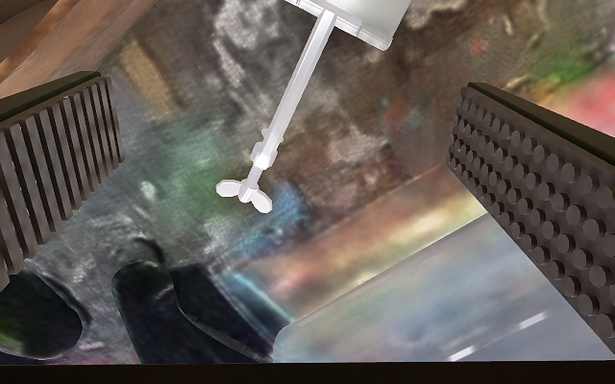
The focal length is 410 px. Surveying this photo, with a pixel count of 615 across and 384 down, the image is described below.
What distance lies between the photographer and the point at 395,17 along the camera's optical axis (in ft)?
0.545

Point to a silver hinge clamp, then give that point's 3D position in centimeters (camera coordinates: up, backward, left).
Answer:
(388, 15), at (7.1, -16.6, -3.3)

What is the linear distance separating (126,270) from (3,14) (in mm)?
132

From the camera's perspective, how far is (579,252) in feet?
0.199

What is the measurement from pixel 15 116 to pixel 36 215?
17 mm

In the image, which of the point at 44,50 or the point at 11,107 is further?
the point at 44,50

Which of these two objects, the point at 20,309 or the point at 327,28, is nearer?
the point at 327,28

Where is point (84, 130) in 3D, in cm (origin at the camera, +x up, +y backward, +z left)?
(1.3, -8.7, 4.7)

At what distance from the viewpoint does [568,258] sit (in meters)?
0.065

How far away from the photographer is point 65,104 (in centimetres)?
7.9

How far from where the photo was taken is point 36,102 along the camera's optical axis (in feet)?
0.247

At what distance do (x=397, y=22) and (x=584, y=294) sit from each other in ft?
0.447

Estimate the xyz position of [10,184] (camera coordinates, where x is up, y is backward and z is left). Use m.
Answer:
(0.001, -0.064, 0.046)

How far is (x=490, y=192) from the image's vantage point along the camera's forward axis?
0.089m

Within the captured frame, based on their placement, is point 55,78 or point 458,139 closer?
point 458,139

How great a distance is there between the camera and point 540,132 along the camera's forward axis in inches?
2.84

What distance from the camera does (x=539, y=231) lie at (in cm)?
7.2
